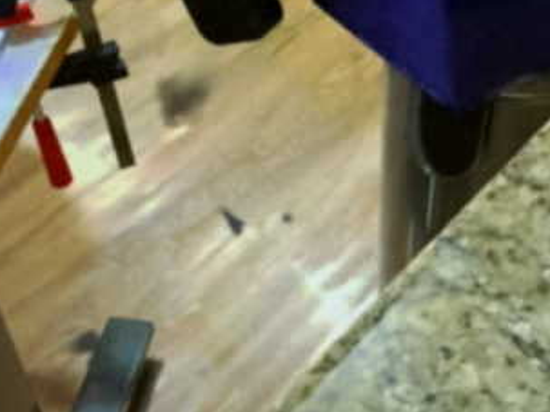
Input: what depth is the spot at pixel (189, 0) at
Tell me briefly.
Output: Looks like 0.232 m.
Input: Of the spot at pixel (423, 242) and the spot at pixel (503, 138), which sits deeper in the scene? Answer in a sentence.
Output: The spot at pixel (423, 242) is more distant.
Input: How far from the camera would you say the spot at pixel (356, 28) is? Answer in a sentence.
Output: The spot at pixel (356, 28) sits about 1.115 m away.
